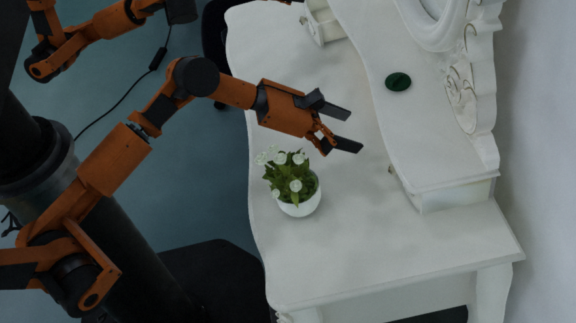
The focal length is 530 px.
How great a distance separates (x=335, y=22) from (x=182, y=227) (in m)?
1.070

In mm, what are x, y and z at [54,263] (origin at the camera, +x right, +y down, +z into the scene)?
(-288, 127, 639)

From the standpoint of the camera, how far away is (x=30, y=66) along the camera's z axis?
1007 mm

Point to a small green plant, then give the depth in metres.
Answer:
[300, 189], 0.960 metres

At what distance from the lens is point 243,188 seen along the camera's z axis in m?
2.103

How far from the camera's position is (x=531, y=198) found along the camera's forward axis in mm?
928

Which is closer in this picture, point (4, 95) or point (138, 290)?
point (4, 95)

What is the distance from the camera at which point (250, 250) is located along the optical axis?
6.284 ft

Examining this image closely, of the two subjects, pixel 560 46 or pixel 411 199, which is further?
pixel 411 199

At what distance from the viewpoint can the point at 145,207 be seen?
7.000ft

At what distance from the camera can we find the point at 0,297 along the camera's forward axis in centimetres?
197.8

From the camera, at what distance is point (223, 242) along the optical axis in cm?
147.6

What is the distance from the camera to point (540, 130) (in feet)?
2.743

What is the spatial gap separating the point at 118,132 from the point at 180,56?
2138 mm

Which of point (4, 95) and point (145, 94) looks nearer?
point (4, 95)

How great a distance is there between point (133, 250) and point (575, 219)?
755 millimetres

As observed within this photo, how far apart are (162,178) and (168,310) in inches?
43.97

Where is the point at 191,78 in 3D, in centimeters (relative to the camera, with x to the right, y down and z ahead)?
(-12.9, -11.1, 69.5)
